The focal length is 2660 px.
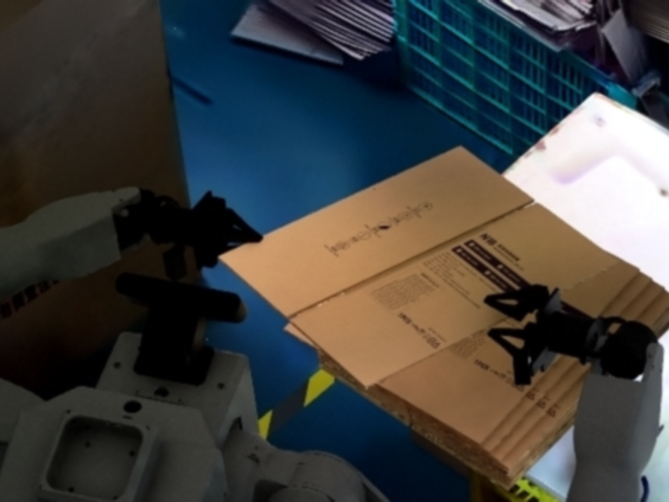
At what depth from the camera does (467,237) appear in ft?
12.83

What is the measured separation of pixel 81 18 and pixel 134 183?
1.447 feet

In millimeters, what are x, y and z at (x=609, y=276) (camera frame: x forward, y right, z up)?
(4361, 452, -42)

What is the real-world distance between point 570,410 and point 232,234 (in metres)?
0.66

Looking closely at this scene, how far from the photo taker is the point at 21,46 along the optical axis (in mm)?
4368

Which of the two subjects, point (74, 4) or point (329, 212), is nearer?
point (329, 212)

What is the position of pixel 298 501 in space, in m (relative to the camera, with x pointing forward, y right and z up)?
(3.471, -0.046, -0.327)

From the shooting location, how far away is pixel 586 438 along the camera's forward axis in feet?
11.86

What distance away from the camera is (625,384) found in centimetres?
360.7

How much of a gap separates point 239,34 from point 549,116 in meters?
0.81

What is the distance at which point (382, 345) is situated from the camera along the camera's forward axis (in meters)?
3.72

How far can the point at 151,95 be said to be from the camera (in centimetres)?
470.1

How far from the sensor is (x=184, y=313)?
3.51 meters

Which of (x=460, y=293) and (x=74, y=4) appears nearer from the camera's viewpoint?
(x=460, y=293)

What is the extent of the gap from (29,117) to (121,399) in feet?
3.85

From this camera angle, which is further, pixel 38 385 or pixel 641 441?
pixel 38 385

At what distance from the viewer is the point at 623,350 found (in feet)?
11.86
